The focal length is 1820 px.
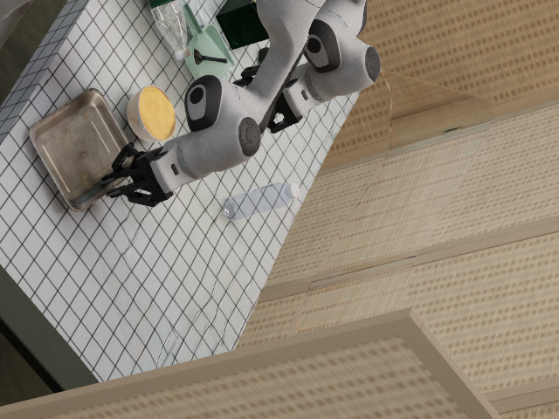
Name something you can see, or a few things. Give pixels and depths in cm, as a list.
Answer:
- light green dustpan (211,40): 392.8 cm
- clear bottle (258,199): 375.9 cm
- silver metal tray (64,162): 342.4 cm
- bowl (155,105): 362.3 cm

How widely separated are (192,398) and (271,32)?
36.21 inches

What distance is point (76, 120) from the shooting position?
349.0 centimetres

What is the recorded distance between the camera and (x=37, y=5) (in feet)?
15.173

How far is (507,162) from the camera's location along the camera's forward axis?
424.6 centimetres

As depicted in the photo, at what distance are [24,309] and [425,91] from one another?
5.439ft

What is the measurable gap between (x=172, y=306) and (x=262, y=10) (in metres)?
0.660

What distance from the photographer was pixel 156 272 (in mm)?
3586

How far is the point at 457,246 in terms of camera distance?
13.035 feet

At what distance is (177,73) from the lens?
3.801 m

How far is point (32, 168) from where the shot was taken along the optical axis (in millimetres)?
3361

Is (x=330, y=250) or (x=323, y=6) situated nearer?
(x=323, y=6)

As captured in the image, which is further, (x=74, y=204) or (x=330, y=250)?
(x=330, y=250)

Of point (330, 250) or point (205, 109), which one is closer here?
point (205, 109)

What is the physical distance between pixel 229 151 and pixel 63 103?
390 mm

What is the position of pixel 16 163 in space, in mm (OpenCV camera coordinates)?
(-481, -84, 3326)

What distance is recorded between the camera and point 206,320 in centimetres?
367.9

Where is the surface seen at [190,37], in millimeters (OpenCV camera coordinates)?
(-189, -367, 3872)
